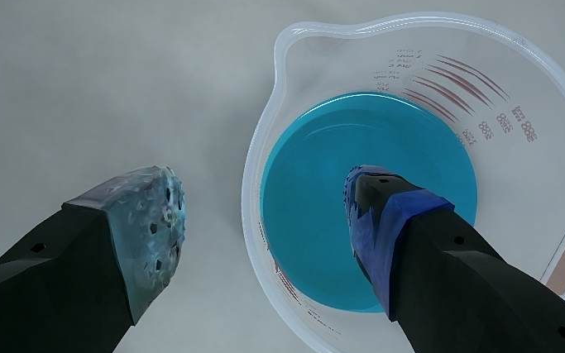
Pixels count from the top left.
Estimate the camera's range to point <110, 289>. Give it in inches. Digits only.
4
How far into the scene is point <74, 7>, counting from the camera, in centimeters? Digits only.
19
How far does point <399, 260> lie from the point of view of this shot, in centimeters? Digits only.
9
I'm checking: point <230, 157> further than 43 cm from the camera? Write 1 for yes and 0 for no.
0
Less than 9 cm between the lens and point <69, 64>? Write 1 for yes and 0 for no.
0
